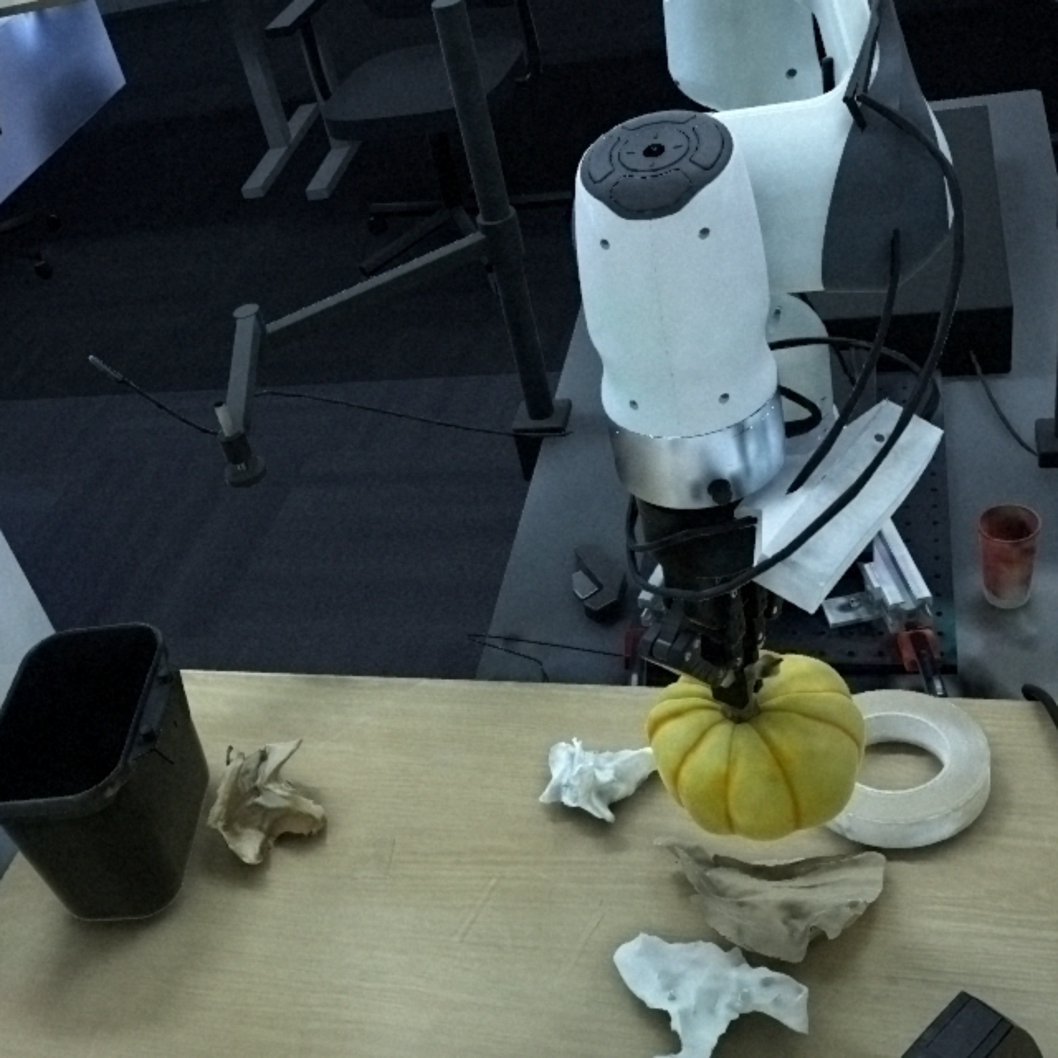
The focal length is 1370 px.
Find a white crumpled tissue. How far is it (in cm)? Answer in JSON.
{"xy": [597, 774], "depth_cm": 104.6}
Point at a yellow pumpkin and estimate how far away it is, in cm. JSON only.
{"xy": [729, 774], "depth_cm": 80.7}
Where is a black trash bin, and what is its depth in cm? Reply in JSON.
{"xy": [90, 830], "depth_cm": 101.5}
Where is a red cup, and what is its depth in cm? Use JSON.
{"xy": [999, 549], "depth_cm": 120.8}
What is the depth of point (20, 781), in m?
1.089
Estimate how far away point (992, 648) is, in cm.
122.5
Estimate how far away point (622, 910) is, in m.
0.992
